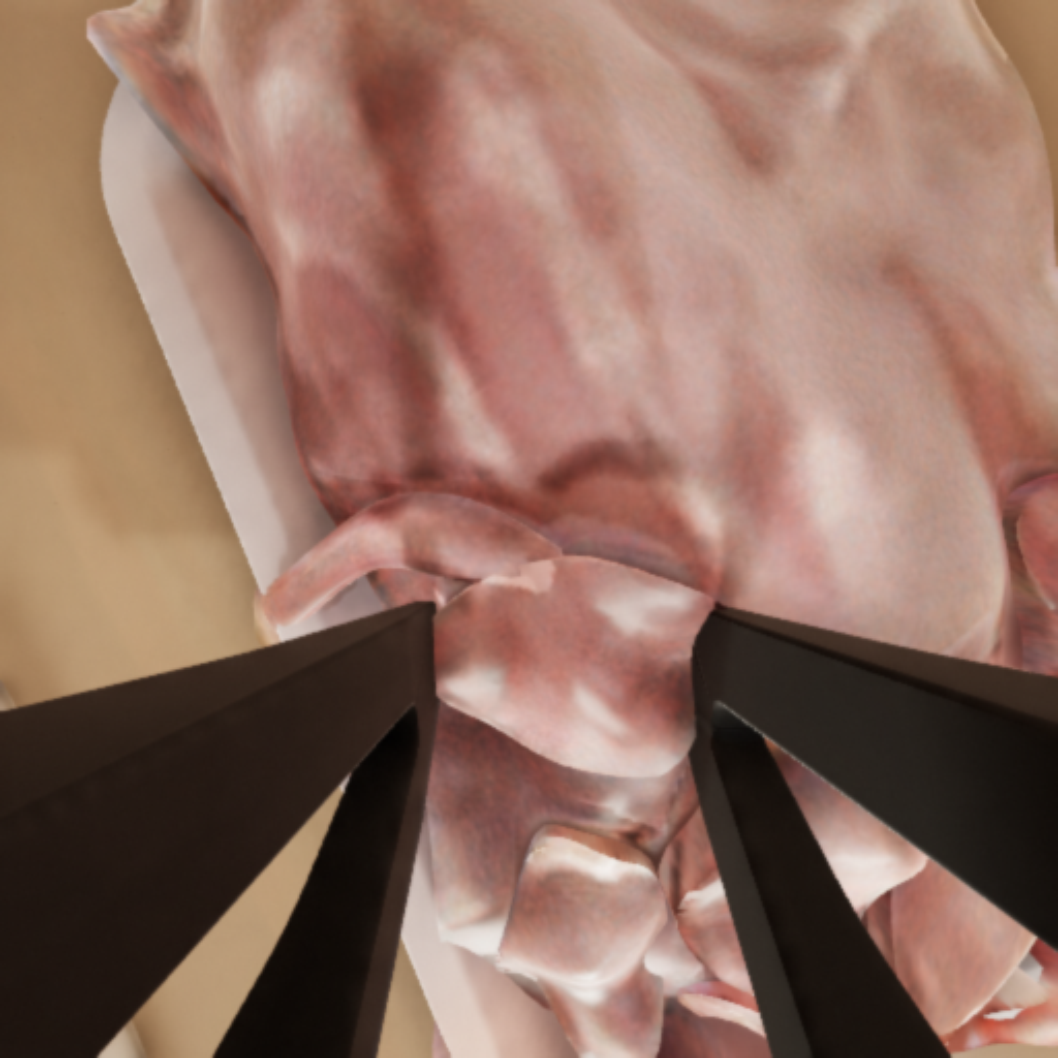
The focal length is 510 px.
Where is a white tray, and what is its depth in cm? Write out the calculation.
Location: (156, 201)
Endpoints: (163, 350), (274, 305)
Apparent size = √((274 − 163)² + (350 − 305)²) = 120 px
Actual size ≈ 2.0 cm
Distance from the camera = focal length × actual size ÷ apparent size = 510 × 2.0 ÷ 120 = 8.5 cm
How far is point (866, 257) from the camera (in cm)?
7.8
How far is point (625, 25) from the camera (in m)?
0.073
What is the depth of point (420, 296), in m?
0.062
